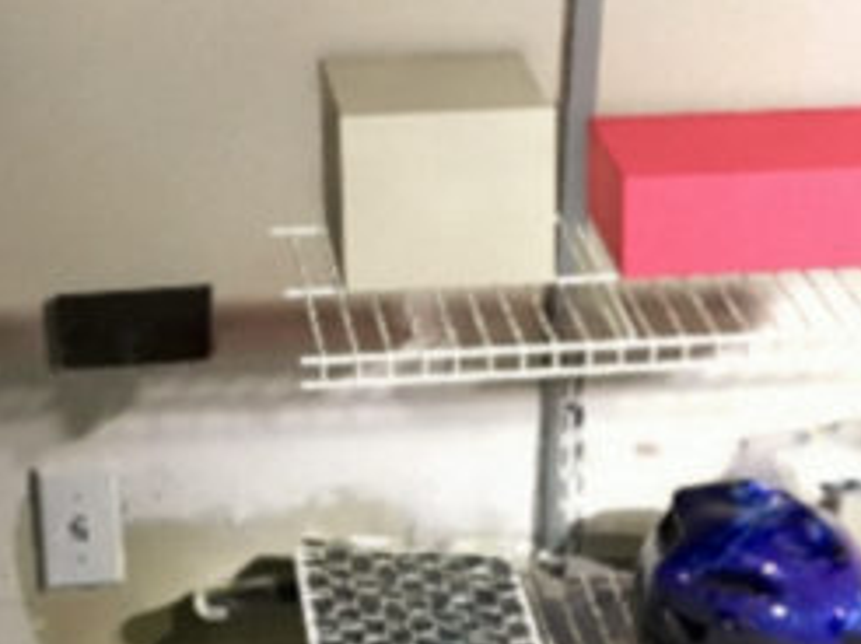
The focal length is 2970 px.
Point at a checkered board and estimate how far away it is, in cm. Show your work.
Location: (351, 600)
Endpoints: (308, 626), (534, 622)
Apparent size = sqrt((534 - 308)^2 + (626 - 622)^2) = 226 px
True size ≈ 19.5 cm
Distance = focal length * true size / apparent size = 2970 * 19.5 / 226 = 256.3 cm
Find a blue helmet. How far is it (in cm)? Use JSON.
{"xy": [761, 572], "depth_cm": 244.6}
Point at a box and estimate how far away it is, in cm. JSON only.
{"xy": [467, 127], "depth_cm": 232.0}
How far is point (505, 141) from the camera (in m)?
2.330
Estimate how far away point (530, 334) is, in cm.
260.5
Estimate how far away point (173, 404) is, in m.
2.575
